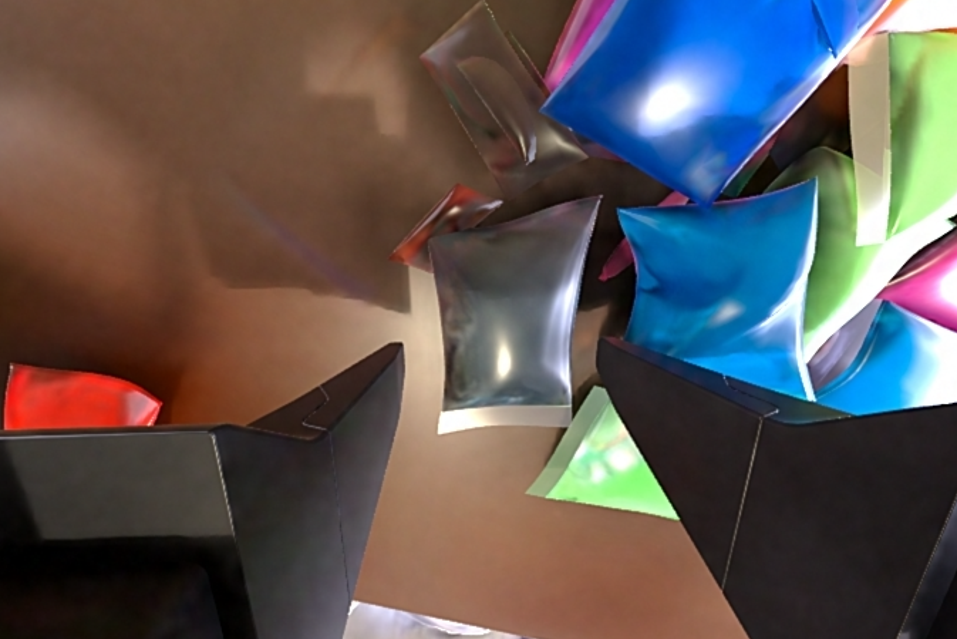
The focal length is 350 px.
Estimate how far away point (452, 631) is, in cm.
54.7
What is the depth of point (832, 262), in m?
0.100
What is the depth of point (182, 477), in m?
0.033
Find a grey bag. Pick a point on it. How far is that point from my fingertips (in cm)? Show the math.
Where the fingertips would meet: pixel (501, 358), depth ~ 10.8 cm
Grey bag: pixel (498, 346), depth ~ 10.4 cm
Forward = object depth - fingertip depth = 10.4 - 10.8 = -0.4 cm
Right of the fingertips ~ -0.1 cm
Down from the fingertips ~ -0.4 cm
Total distance = sqrt(forward**2 + right**2 + down**2) = sqrt((-0.4)**2 + (-0.1)**2 + (-0.4)**2) = 0.6 cm
